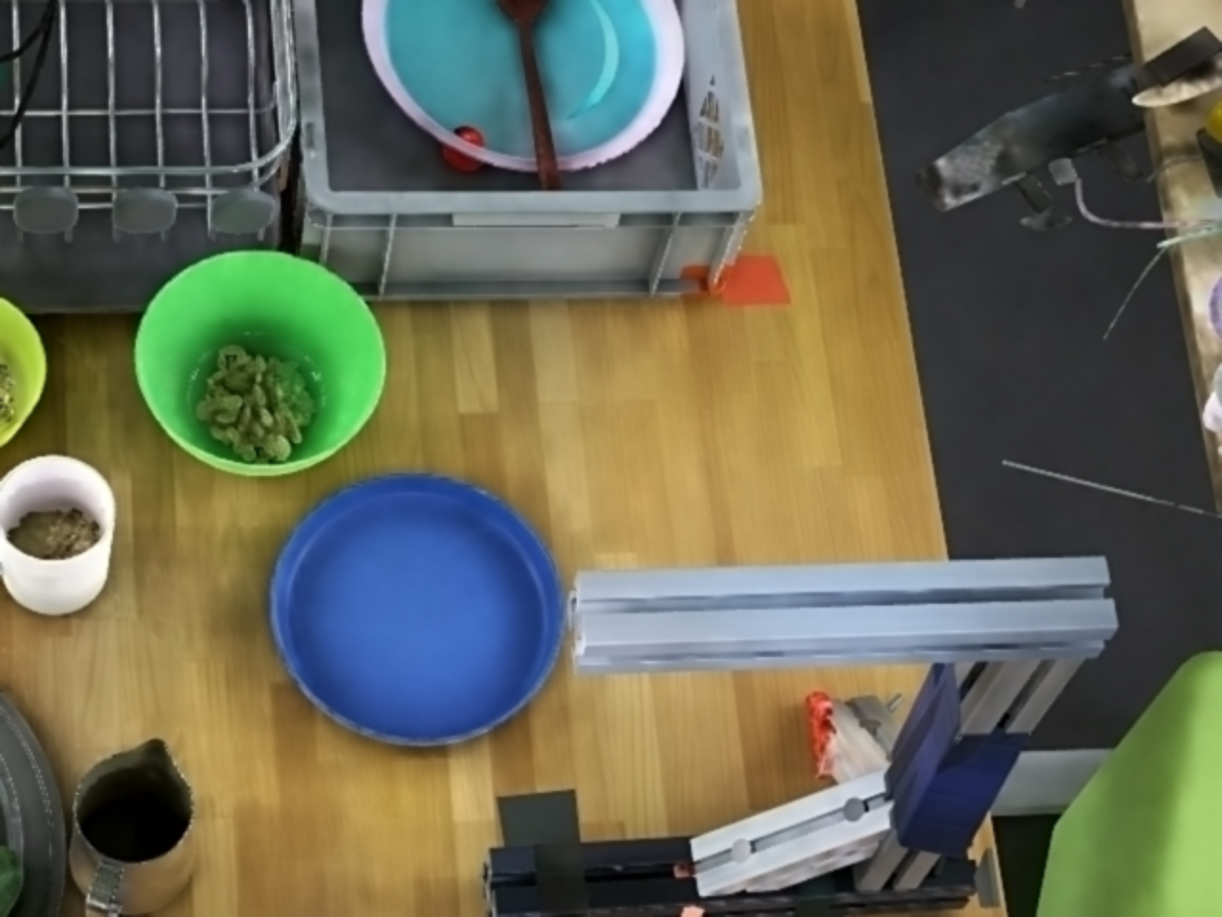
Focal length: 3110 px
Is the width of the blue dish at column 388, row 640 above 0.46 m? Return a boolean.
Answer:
False
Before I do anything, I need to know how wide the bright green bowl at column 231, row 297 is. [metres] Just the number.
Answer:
0.15
